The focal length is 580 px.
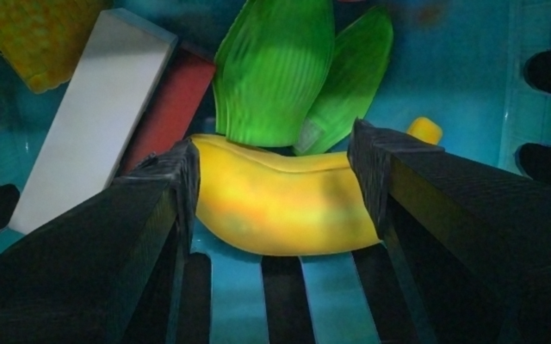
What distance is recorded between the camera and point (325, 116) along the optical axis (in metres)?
0.201

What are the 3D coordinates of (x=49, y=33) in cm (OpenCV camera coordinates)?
(-6.1, -3.7, 15.5)

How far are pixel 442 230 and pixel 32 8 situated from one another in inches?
4.69

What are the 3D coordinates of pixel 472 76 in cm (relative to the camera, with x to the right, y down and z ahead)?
(6.9, -3.3, 20.3)

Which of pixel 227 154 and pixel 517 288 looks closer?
pixel 517 288

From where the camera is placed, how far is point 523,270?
7.4 centimetres

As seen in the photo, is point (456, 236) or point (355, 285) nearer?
point (456, 236)

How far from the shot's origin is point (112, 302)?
7.5 centimetres

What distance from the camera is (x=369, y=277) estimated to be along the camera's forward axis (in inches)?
8.92

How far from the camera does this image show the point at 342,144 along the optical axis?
8.13 inches

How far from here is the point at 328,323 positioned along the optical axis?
176mm

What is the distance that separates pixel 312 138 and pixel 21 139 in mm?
99

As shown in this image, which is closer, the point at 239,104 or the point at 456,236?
the point at 456,236

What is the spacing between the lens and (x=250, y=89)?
17.1 centimetres

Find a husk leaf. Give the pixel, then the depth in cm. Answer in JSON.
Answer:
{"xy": [265, 52], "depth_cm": 16.4}

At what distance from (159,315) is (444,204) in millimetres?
59

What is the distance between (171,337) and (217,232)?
7.0 centimetres

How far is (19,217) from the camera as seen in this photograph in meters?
0.167
